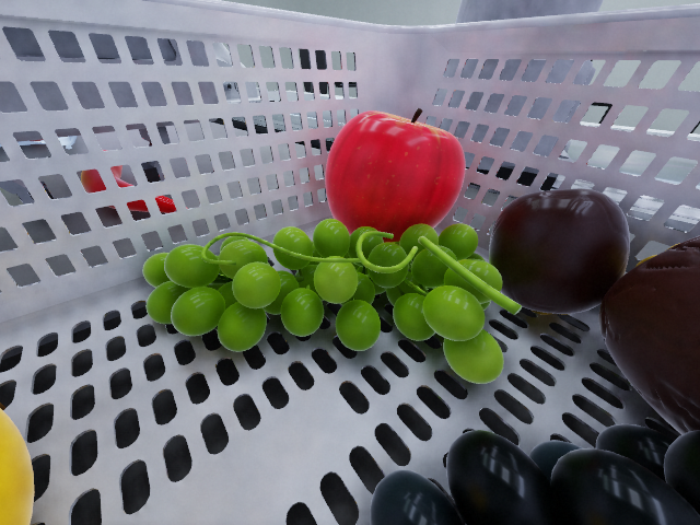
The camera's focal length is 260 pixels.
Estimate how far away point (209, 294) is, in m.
0.087
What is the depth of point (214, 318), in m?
0.087
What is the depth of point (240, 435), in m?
0.072
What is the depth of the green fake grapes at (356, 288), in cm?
8.8
